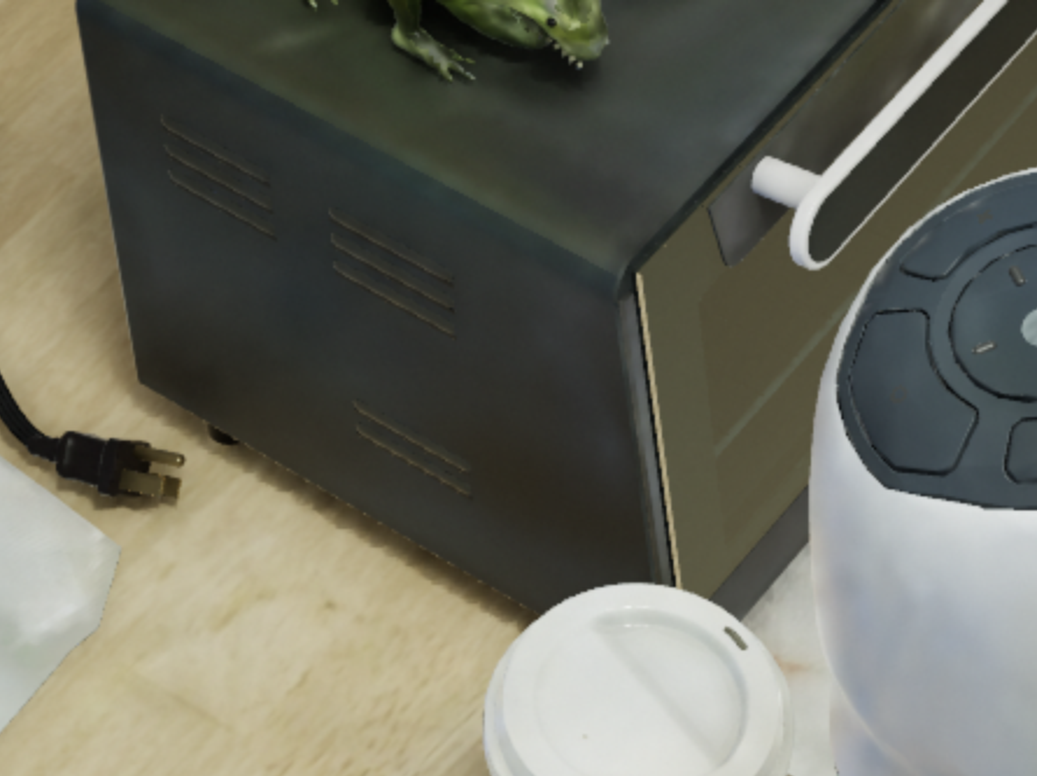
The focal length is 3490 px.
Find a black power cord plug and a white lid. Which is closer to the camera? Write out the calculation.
Black power cord plug: pixel (129, 455), depth ≈ 118.5 cm
White lid: pixel (711, 709), depth ≈ 100.2 cm
Comparison: 100.2 < 118.5
Answer: white lid
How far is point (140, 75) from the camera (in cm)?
106.5
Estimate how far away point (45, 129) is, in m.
1.308
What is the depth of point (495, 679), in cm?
101.2
